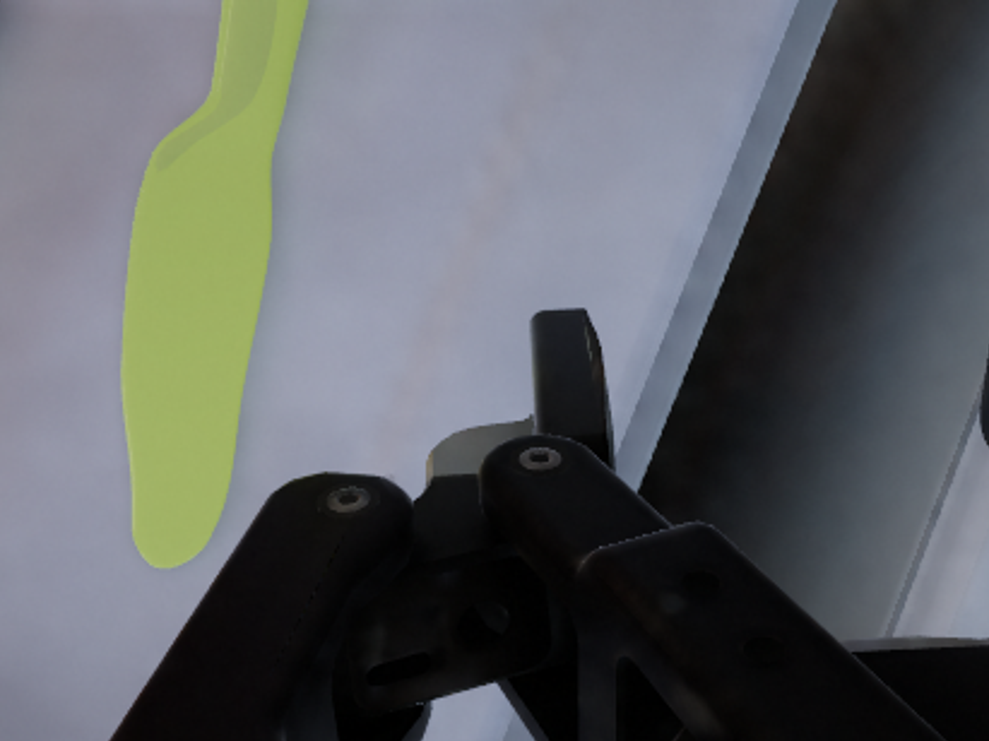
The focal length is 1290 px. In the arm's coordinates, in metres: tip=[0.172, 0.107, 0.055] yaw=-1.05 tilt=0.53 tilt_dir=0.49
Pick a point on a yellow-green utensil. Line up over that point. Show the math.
Yellow-green utensil: at (172, 335)
Spot straight below the gripper: (673, 399)
Gap right in the image ≈ -0.096 m
Gap up in the image ≈ 0.014 m
Image right, in the arm's axes = (cos(yaw), sin(yaw)) = (cos(-1.05), sin(-1.05)) = (0.498, -0.867)
Image up, in the arm's axes = (-sin(yaw), cos(yaw)) = (0.867, 0.498)
Move = gap right × image right + gap up × image up = -0.096 × (0.498, -0.867) + 0.014 × (0.867, 0.498) = (-0.036, 0.090) m
Target = tip + move = (0.172, 0.107) + (-0.036, 0.090) = (0.136, 0.197) m
Length of the move = √((-0.036)² + 0.090²) = 0.097 m
Lined up to begin with (within 0.02 m)? 0.097 ≥ 0.02, so no
